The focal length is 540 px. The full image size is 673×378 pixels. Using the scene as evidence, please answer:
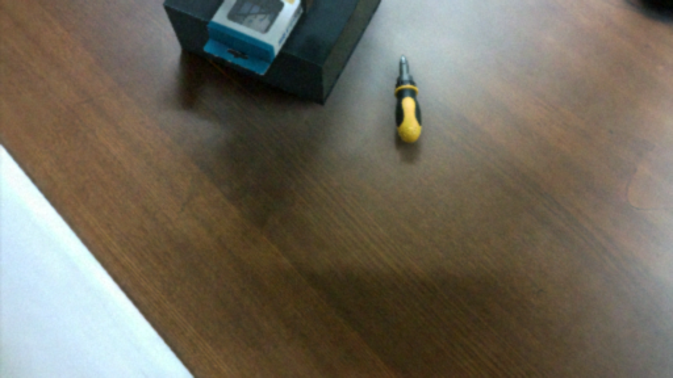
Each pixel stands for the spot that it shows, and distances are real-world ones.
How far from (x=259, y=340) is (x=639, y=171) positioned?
1.542 feet

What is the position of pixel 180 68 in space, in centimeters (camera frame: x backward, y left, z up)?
(-67.2, 19.5, 15.0)

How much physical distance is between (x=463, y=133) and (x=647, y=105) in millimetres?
232

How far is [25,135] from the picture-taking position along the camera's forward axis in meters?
0.635

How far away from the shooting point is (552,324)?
556 millimetres

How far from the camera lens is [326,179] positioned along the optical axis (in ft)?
2.023

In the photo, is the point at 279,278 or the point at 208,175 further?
the point at 208,175

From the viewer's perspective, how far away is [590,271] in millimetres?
578

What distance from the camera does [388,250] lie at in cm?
58.5

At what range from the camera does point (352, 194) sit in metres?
0.609

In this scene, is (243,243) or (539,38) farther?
(539,38)

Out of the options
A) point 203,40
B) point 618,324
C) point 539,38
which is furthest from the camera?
point 539,38

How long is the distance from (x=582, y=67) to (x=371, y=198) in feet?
1.066

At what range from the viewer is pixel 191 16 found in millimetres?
605

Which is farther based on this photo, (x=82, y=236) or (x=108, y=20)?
(x=108, y=20)

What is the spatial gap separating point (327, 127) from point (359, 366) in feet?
0.898

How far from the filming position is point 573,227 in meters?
0.596

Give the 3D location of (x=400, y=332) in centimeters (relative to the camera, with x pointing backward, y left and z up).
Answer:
(-55.2, -6.5, -14.8)

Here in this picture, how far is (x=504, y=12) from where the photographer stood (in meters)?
0.710

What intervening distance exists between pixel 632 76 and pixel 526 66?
0.435 feet

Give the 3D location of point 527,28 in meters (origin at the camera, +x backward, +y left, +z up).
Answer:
(-0.700, -0.249, 0.210)

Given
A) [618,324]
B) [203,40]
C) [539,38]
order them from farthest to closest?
[539,38], [203,40], [618,324]

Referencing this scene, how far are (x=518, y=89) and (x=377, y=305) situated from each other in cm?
32.1
